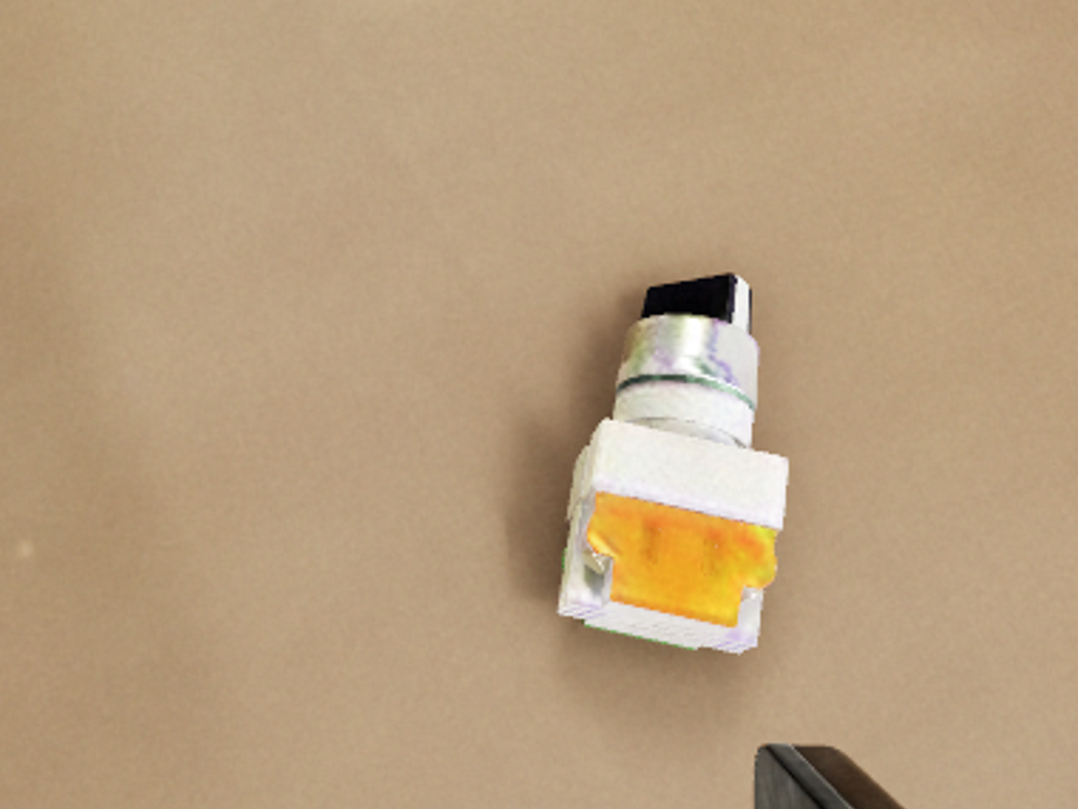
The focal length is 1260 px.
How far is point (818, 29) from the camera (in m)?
0.312
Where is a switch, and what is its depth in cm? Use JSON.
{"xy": [679, 435], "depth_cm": 24.4}
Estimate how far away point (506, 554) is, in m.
0.265
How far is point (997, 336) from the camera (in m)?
0.286
